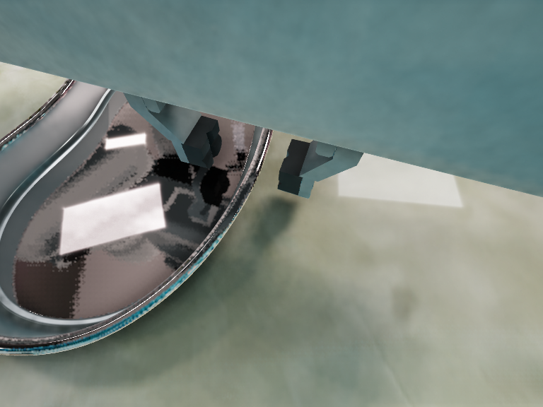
measured depth of the spot at pixel 255,379 (millimetres): 94
measured depth of the spot at pixel 13,106 (millimetres): 159
measured depth of the spot at pixel 259,378 (millimetres): 94
measured depth of the spot at pixel 289,235 (millimetres): 122
